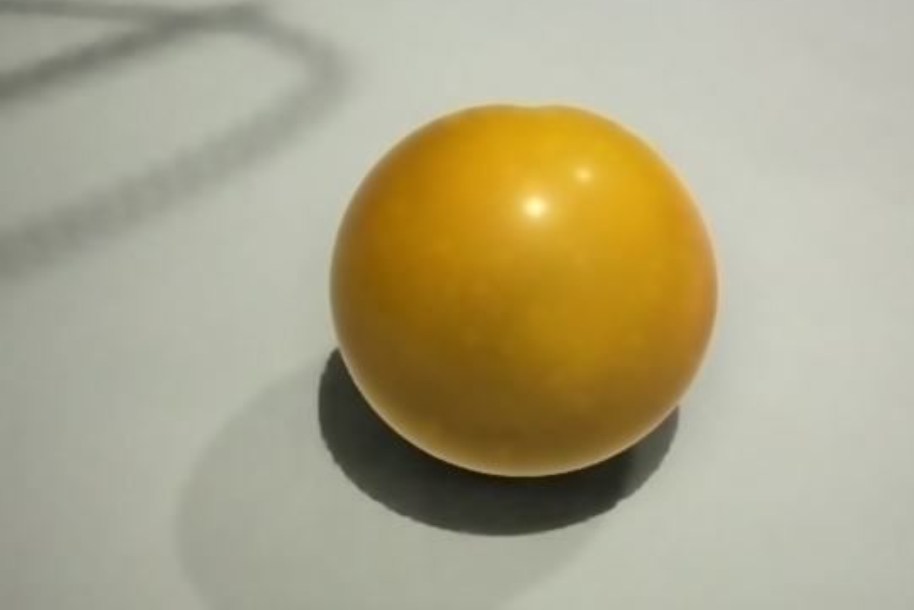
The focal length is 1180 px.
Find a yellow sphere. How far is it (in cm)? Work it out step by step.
Location: (453, 308)
Opposite edges: (329, 290), (718, 290)
Apparent size = 718 - 329 = 389 px
Actual size ≈ 5.9 cm
Distance = focal length * actual size / apparent size = 1180 * 5.9 / 389 = 17.9 cm
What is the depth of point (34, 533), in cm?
18.5
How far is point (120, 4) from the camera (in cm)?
31.9
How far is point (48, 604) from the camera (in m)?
0.175
